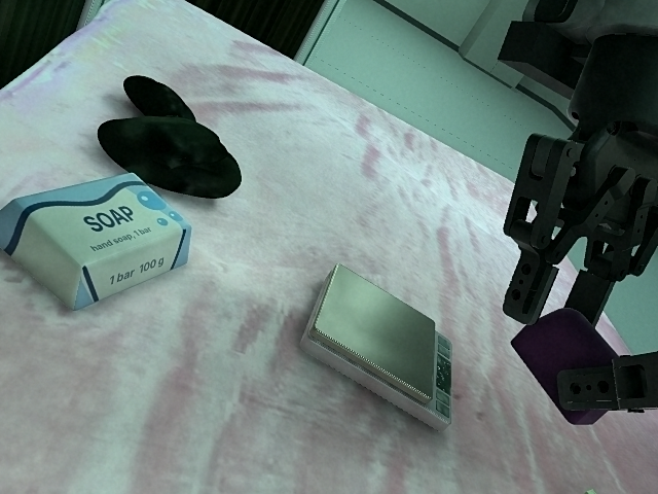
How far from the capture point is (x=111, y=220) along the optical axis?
352mm

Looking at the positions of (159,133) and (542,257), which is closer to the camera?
(542,257)

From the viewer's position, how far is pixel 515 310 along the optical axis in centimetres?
35.7

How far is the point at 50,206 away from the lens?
13.18 inches

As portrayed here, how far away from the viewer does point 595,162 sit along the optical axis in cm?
33.0

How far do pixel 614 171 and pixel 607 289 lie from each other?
0.270ft

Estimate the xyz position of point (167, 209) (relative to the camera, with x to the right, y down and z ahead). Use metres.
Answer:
(-0.105, -0.024, 0.392)

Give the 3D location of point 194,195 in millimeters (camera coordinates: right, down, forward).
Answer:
(-105, -41, 472)

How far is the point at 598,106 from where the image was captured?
0.332 meters

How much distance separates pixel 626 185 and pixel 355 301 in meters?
0.199

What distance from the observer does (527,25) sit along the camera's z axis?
1.217 ft

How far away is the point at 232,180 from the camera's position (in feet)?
1.542

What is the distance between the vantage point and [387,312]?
1.509ft

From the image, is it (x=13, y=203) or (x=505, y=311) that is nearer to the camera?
(x=13, y=203)

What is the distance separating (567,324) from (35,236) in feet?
0.998

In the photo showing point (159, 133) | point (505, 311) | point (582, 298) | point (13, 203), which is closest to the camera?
point (13, 203)
